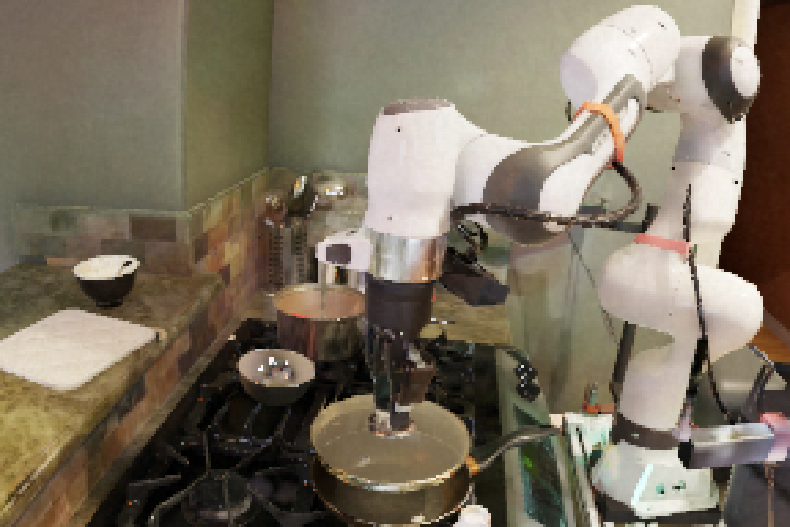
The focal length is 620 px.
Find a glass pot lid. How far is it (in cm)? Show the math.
Pixel: (401, 462)
Opposite edges: (310, 443), (471, 443)
Size in the image = 471 - 310 = 161 px
Real size ≈ 18.9 cm
Depth = focal length · real size / size in the image = 620 · 18.9 / 161 = 72.8 cm
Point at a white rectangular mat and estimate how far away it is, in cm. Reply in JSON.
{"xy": [89, 344], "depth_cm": 81.5}
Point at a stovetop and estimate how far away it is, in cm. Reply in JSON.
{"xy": [133, 506], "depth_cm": 73.3}
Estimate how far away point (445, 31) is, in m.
1.394
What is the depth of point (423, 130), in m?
0.561
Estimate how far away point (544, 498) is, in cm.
92.1
